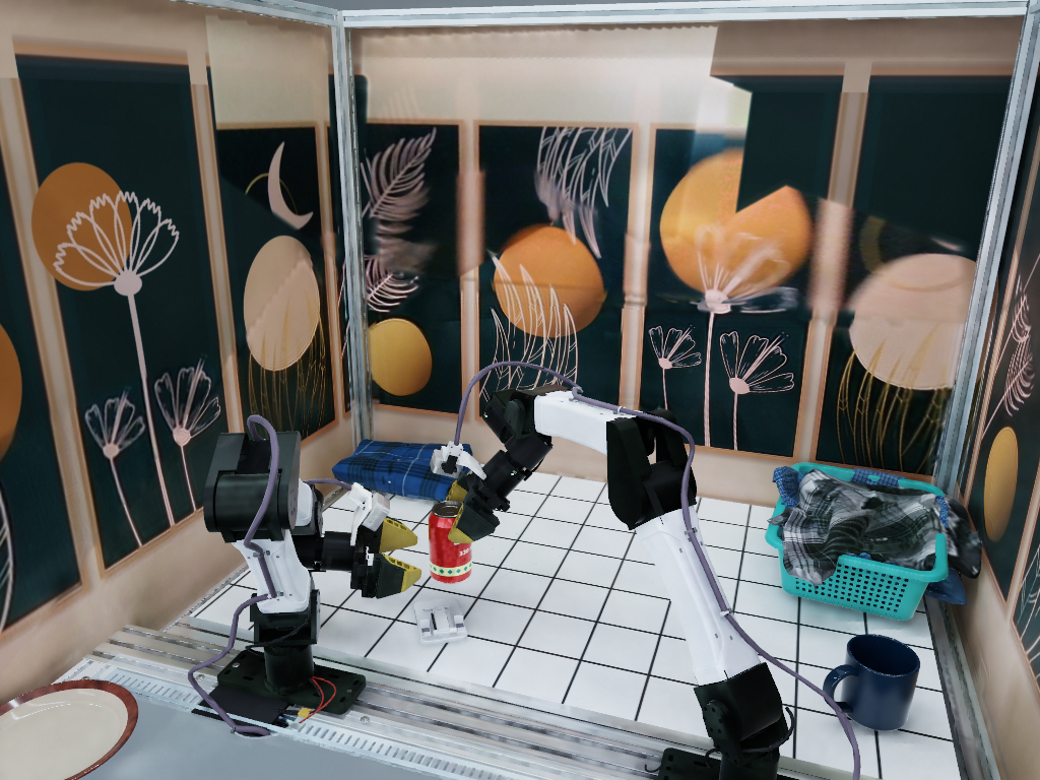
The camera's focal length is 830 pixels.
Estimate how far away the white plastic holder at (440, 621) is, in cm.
127.1
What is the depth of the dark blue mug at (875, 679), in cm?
111.6
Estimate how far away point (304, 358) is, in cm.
167.5
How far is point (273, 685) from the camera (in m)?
1.11
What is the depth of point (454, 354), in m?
1.80
